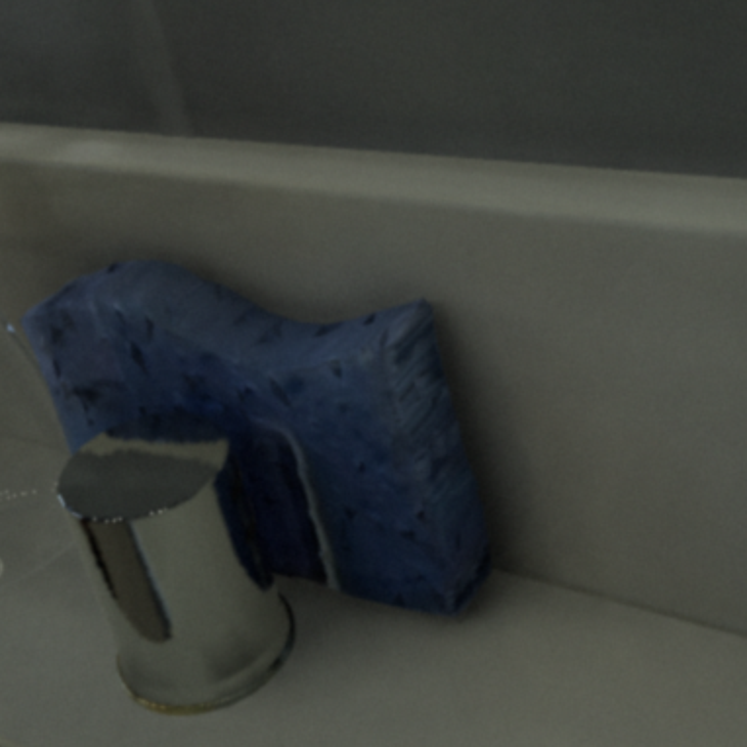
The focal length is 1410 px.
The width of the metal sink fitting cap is 3.9 cm.
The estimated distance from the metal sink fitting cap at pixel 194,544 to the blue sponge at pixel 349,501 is 4.0 cm.
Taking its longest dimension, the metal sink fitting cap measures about 6.9 cm.
